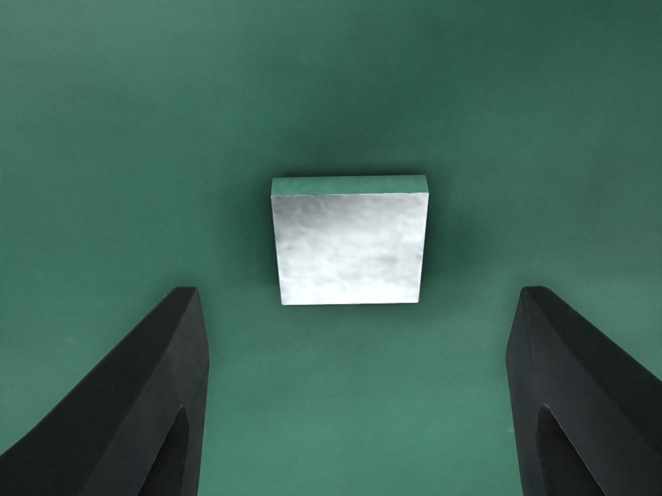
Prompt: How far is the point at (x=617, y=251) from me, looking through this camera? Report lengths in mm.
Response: 96

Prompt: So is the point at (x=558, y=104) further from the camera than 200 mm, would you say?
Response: no

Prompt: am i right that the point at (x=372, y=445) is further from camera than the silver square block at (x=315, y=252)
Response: yes

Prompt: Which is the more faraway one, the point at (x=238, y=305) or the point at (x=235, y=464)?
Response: point at (x=235, y=464)

